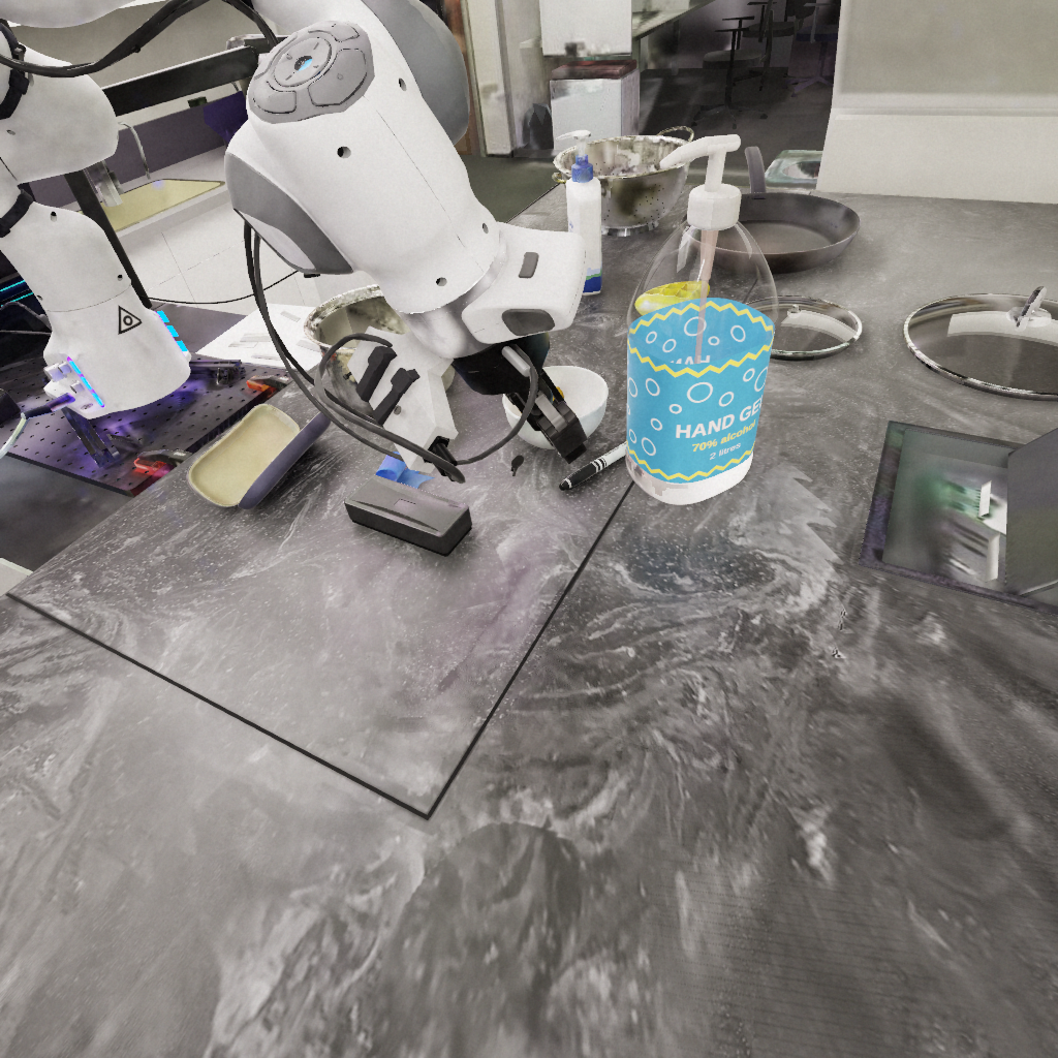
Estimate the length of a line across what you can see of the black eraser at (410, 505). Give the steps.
Real size ≈ 5.4 cm
Edge pixels: (398, 539), (417, 488)
Size in pixels = √((417 − 398)² + (539 − 488)²) = 54 px
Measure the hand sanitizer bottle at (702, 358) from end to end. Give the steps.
Real size ≈ 23.8 cm
Edge pixels: (701, 502), (703, 228)
Size in pixels = √((703 − 701)² + (502 − 228)²) = 274 px
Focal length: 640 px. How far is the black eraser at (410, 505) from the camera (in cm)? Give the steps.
Depth = focal length × real size / size in pixels = 640 × 5.4 / 54 = 64.0 cm
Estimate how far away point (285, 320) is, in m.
1.17
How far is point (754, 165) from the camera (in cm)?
115.3
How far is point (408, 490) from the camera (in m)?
0.64
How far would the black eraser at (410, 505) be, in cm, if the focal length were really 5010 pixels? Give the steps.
Depth = focal length × real size / size in pixels = 5010 × 5.4 / 54 = 501.0 cm
